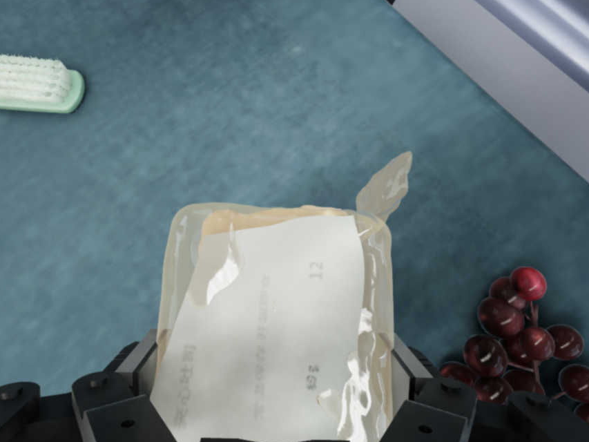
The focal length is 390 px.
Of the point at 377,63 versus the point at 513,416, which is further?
the point at 377,63

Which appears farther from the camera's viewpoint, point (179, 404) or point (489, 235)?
point (489, 235)

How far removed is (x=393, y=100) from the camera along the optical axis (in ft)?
0.90

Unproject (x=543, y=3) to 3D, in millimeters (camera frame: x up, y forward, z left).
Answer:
(179, 345, -205)

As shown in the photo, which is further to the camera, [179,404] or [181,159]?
[181,159]

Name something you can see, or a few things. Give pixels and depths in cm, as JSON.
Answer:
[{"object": "light green brush", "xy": [7, 83], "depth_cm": 25.8}, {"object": "dark red grapes", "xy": [508, 298], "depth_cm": 22.5}]

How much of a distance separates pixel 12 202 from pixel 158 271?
115mm

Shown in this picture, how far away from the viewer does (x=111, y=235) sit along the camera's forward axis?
9.91 inches

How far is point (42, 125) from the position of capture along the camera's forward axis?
10.69 inches

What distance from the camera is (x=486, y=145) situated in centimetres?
26.6

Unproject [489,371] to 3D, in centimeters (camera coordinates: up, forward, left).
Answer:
(-7.4, 19.8, -9.6)

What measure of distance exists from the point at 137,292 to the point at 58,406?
0.510ft

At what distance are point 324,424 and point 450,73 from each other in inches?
9.83

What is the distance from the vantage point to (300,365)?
0.12 m

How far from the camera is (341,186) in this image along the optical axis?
0.852ft

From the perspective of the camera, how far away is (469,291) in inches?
9.57

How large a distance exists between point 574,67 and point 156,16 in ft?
1.10

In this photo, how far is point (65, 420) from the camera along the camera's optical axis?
0.09 m
